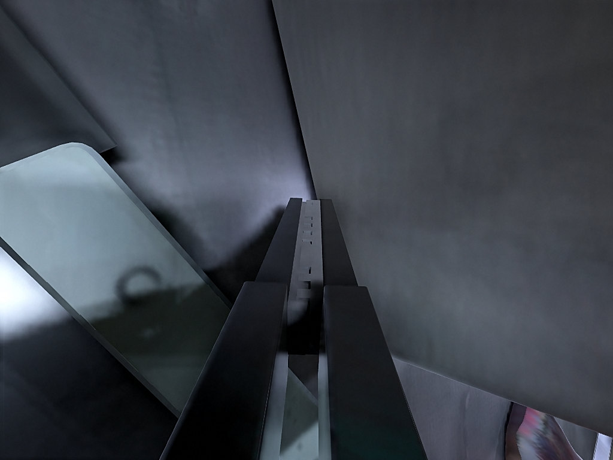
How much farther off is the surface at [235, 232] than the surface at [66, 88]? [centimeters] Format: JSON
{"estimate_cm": 2.8}
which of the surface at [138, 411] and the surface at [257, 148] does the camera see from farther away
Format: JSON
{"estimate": "surface at [257, 148]"}
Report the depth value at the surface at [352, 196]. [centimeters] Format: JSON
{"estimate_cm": 7.9}
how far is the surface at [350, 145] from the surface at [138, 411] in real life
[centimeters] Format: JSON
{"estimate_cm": 8.6}
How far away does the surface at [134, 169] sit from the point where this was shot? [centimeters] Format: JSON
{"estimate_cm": 6.7}
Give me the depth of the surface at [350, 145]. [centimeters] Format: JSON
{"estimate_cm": 7.6}
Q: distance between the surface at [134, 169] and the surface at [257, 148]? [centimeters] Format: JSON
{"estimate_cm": 3.7}
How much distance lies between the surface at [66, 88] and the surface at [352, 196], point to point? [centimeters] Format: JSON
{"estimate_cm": 7.0}
